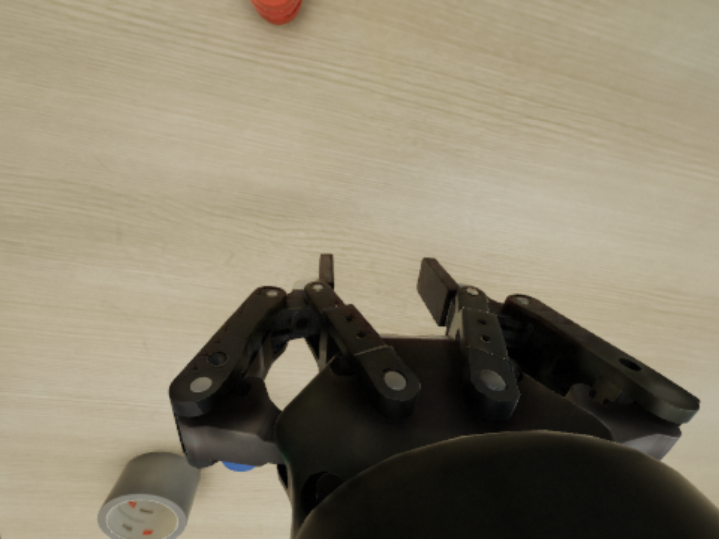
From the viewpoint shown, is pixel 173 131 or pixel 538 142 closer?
pixel 173 131

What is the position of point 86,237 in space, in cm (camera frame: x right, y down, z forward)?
(-23.8, -2.8, 22.6)

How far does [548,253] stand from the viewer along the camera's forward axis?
0.318m

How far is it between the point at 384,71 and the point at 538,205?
18.7 centimetres

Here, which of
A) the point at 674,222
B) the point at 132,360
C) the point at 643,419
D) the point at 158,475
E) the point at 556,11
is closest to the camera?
the point at 643,419

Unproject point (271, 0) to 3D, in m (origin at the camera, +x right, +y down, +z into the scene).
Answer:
(-0.056, -0.165, 0.174)

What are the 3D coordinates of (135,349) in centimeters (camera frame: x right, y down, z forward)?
(-23.1, 8.1, 27.3)

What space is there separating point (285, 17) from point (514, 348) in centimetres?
24.3

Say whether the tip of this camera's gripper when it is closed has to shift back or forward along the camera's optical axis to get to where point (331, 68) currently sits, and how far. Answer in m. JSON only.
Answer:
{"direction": "forward", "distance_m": 0.044}

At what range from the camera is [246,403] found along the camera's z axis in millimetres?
75

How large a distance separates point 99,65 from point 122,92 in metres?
0.020

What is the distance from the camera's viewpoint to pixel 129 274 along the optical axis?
0.245 metres

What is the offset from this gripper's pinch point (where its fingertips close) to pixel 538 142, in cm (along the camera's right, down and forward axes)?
(14.4, -10.9, 9.8)

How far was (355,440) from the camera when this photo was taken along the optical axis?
65mm

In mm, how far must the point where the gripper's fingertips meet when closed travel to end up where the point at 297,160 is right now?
126

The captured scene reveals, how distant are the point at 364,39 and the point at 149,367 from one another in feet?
1.178

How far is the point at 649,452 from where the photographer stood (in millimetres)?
89

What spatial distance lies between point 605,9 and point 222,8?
0.283m

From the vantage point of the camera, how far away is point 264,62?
20.8 cm

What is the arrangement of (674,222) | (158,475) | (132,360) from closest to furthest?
(132,360)
(158,475)
(674,222)

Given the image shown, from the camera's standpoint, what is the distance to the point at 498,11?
0.747ft

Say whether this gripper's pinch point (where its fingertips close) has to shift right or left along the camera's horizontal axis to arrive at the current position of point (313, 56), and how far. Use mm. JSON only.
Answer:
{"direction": "left", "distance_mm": 43}

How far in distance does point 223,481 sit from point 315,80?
468 millimetres

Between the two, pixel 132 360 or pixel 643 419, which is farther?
pixel 132 360

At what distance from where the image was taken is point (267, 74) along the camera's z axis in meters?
0.211

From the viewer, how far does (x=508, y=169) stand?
10.86 inches
